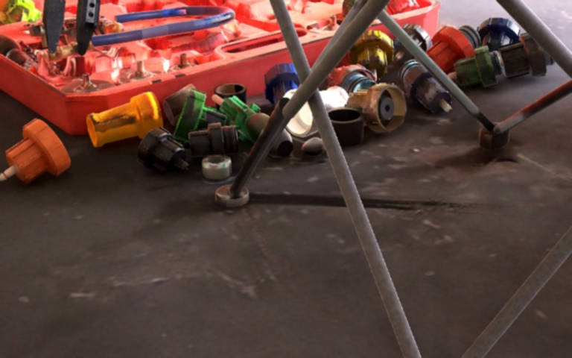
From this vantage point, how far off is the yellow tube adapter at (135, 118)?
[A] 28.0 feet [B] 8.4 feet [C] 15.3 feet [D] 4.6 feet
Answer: D
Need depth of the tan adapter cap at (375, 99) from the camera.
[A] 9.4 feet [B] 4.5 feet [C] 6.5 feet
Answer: B
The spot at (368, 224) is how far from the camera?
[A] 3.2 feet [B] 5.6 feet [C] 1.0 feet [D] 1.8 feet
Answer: A
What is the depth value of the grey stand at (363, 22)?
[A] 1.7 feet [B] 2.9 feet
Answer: B
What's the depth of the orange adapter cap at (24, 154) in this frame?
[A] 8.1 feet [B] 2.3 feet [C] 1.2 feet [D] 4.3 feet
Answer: D
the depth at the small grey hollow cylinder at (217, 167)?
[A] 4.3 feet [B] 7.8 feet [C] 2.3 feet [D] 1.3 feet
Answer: A
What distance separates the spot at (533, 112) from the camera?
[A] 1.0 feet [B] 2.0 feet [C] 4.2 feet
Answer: C
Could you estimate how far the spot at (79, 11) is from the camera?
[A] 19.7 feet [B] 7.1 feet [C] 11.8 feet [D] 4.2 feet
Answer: D
